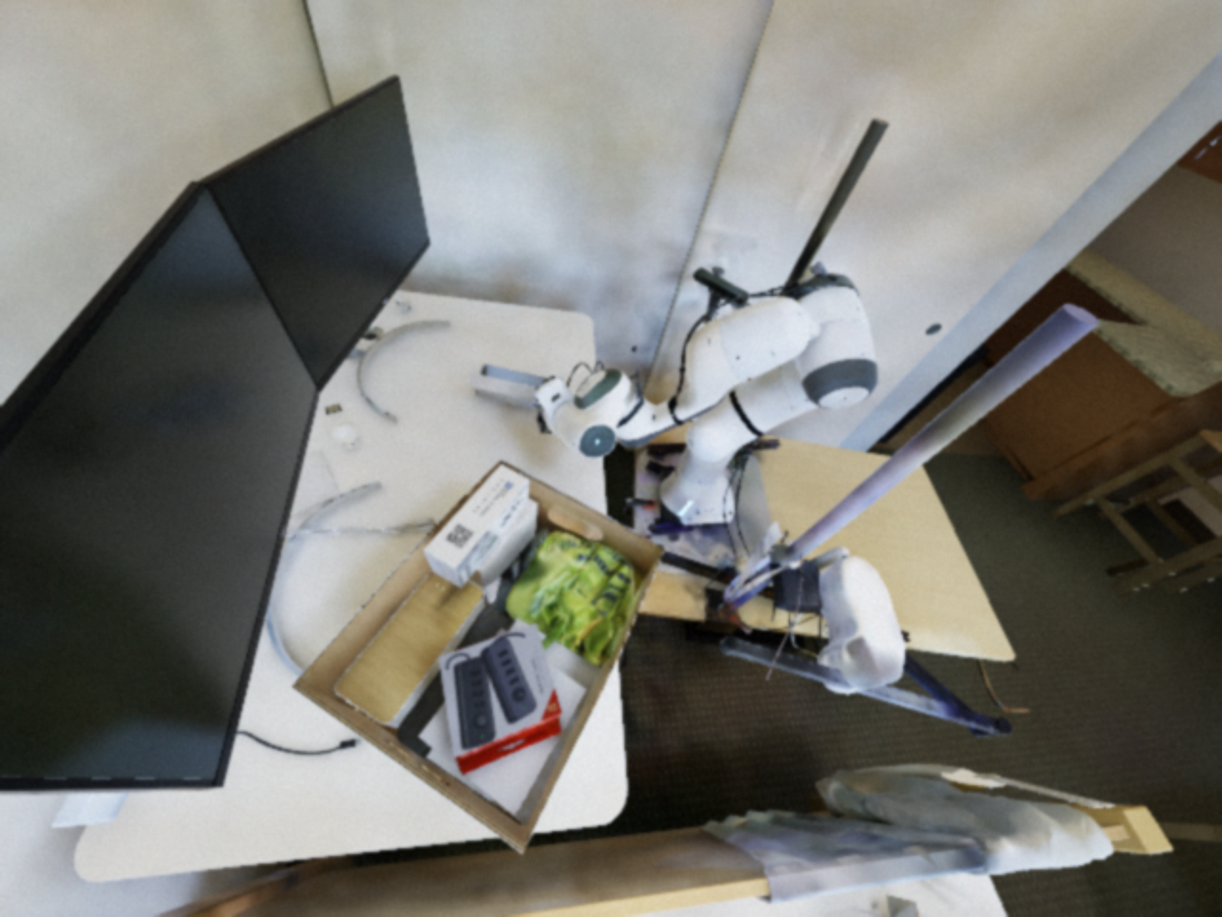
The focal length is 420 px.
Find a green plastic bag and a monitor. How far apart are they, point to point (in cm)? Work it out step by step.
Green plastic bag: at (564, 579), depth ≈ 70.4 cm
Monitor: at (151, 681), depth ≈ 38.5 cm
Offset in the image plane ≈ 34.2 cm
Depth offset = 70.4 − 38.5 = 31.9 cm
Total distance = √(offset in the image plane² + depth offset²) = √(34.2² + 31.9²) = 46.8 cm
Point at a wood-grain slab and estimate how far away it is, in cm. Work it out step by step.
Location: (384, 665)
Edge pixels: (387, 624), (434, 659)
Span in the image = √((434 − 387)² + (659 − 624)²) = 59 px
Physical span ≈ 8.7 cm
Depth = focal length × physical span / span in the image = 420 × 8.7 / 59 = 61.9 cm
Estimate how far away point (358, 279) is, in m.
0.88
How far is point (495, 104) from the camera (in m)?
1.14
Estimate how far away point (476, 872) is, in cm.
83.8
